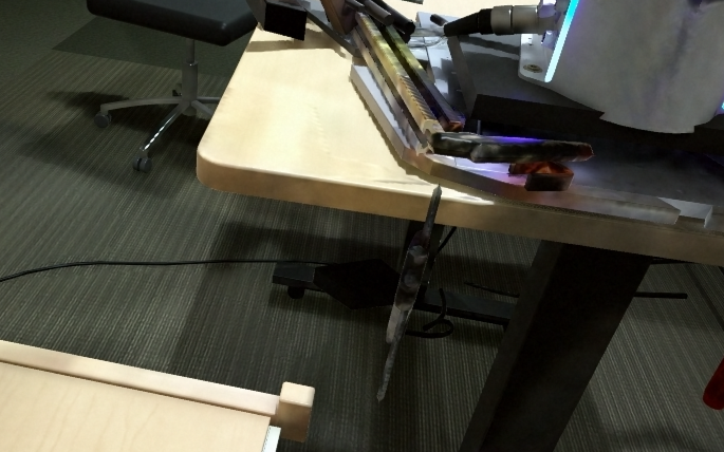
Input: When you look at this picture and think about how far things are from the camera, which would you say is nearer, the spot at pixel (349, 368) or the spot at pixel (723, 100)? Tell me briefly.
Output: The spot at pixel (723, 100) is nearer the lens.
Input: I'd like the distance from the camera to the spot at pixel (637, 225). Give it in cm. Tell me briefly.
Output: Approximately 50.9 cm.
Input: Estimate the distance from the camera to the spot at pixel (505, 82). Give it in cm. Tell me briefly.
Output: Roughly 56.7 cm.
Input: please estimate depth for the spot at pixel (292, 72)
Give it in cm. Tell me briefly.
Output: The depth is 66.0 cm.
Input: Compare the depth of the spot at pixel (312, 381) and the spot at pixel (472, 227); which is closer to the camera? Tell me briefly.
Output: Closer: the spot at pixel (472, 227)
